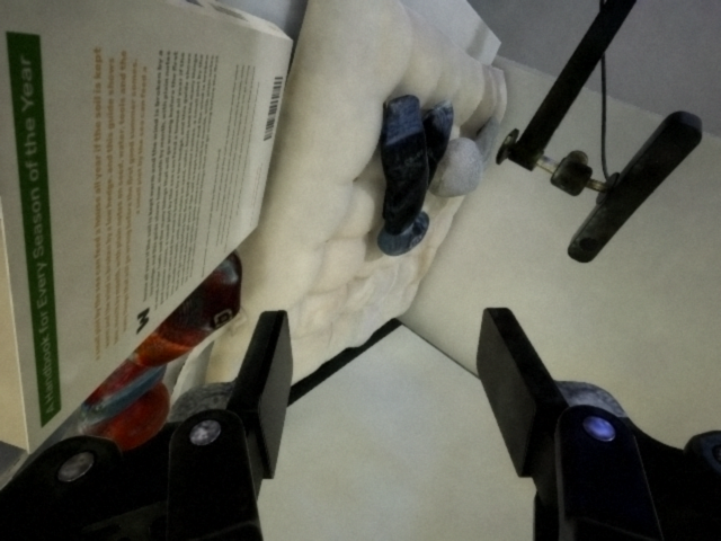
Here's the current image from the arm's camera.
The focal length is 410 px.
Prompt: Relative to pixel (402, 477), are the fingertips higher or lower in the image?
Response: higher

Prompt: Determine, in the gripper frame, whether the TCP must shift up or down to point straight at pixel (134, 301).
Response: down

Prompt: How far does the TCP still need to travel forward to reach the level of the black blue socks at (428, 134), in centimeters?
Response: 29.6cm

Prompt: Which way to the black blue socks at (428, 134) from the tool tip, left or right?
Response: right

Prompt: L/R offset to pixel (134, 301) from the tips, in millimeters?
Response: left 99mm

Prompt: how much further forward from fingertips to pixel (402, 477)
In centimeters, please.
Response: 20.3cm

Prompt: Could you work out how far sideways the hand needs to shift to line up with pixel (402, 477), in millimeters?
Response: right 40mm

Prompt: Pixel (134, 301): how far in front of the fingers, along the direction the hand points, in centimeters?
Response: 4.4cm

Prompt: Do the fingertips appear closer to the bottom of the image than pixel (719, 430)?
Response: no

